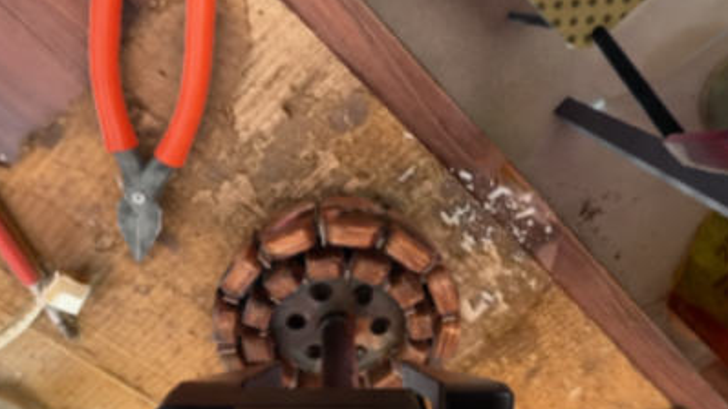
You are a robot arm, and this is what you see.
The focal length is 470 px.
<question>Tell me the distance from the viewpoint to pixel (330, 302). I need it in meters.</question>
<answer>~0.241 m.</answer>
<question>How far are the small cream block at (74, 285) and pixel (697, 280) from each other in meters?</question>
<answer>~1.389 m.</answer>
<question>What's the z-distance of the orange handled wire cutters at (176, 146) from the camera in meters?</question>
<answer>~0.234 m.</answer>
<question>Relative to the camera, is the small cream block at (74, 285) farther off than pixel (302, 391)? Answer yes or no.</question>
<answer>Yes.</answer>
